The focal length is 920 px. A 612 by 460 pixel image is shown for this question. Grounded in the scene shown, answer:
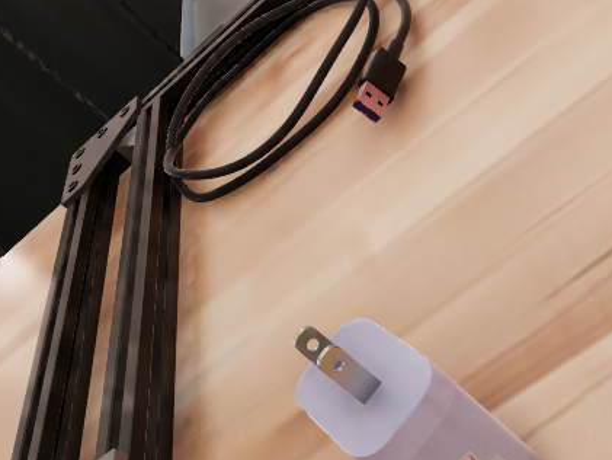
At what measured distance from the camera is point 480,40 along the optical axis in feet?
1.182

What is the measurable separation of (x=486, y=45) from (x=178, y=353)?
0.172 meters

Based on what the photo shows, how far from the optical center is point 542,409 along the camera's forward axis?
0.734 ft

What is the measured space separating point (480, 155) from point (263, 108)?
0.604 ft

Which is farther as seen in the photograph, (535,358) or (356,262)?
(356,262)

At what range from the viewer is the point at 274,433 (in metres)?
0.294

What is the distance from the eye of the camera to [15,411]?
45.2 cm

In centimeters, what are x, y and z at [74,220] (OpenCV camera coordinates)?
(-13.0, -0.5, 51.9)

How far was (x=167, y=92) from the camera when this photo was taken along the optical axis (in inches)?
21.22

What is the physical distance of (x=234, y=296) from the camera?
0.369 m

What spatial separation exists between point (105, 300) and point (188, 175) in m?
0.078

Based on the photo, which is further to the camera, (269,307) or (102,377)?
(102,377)

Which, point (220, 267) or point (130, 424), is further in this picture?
point (220, 267)

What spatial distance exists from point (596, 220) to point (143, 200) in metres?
0.255

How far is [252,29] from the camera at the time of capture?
51.3 cm

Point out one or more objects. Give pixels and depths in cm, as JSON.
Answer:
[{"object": "black coiled cable", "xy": [377, 95], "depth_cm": 36.6}]

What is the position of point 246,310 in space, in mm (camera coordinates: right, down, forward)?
(-23, 31, 355)

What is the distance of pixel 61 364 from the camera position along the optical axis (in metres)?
0.403
